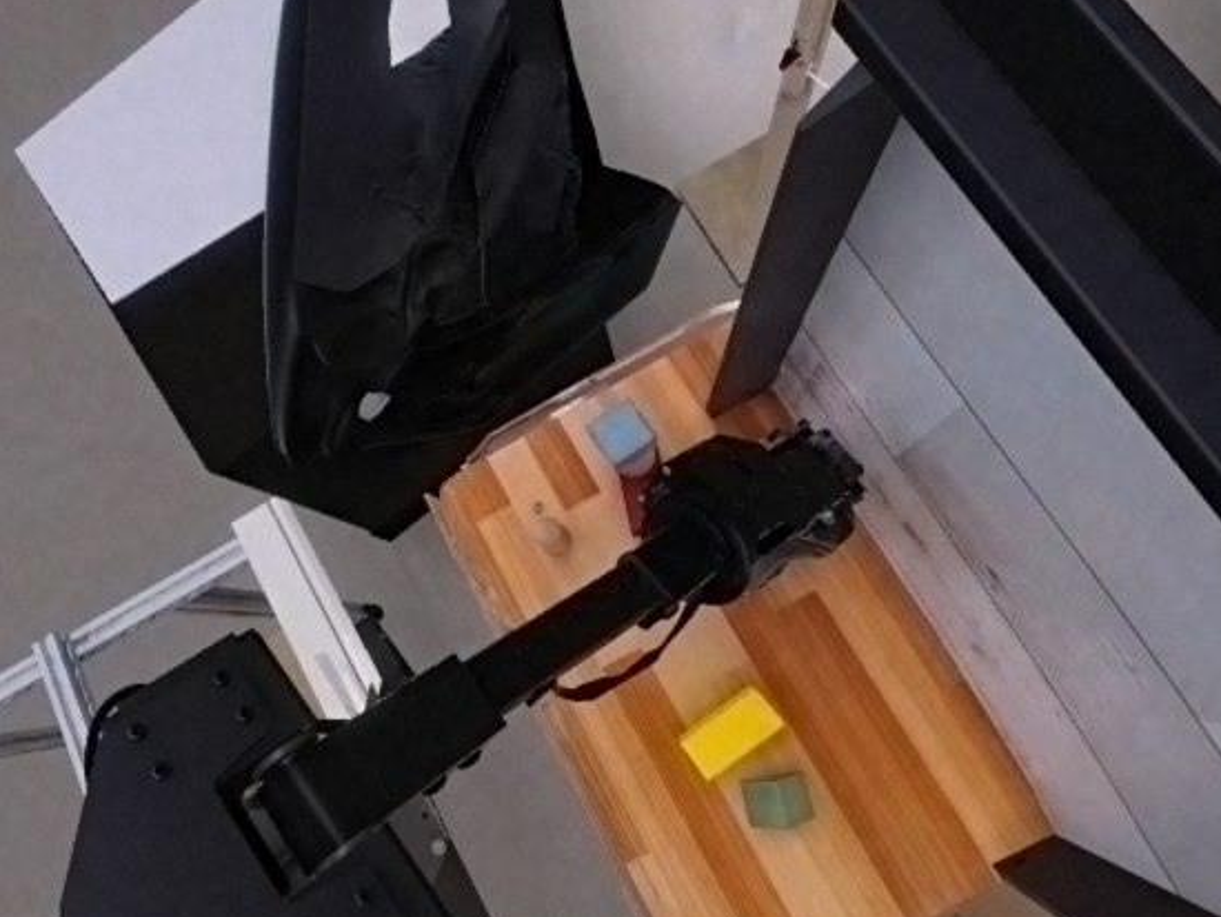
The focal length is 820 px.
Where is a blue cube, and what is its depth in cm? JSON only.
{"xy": [620, 451], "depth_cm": 46.8}
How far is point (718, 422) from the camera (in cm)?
57.9
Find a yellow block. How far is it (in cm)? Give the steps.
Location: (738, 729)
Endpoints: (693, 759), (770, 704)
Size in the image = sqrt((770 - 693)^2 + (759 - 704)^2) = 95 px
Actual size: about 6.0 cm
Depth = focal length * actual size / size in the image = 820 * 6.0 / 95 = 51.8 cm
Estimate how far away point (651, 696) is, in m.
0.56
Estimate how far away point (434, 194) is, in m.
0.64
